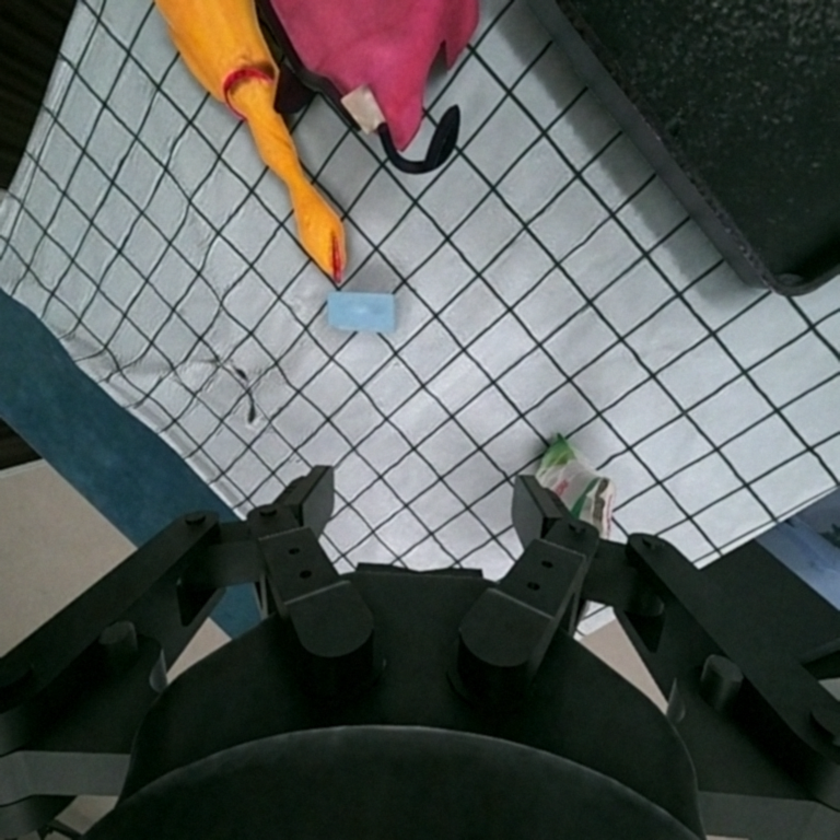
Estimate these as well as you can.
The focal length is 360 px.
- Width of the light blue block please. (Unit: centimeters) Digits only.
= 3.1
- How long is the light blue block in reality? (Unit: centimeters) Digits only.
= 5.0
- Along the viewing direction, how far away is the pink cloth at pixel (334, 43)? (Unit: centimeters) Digits only.
= 24.4
- Distance between the orange rubber chicken at pixel (237, 71) and the light blue block at pixel (352, 303) please
(Unit: centimeters) Digits only.
= 18.3
- Let me know the depth of the orange rubber chicken. (Unit: centimeters) Digits only.
= 26.0
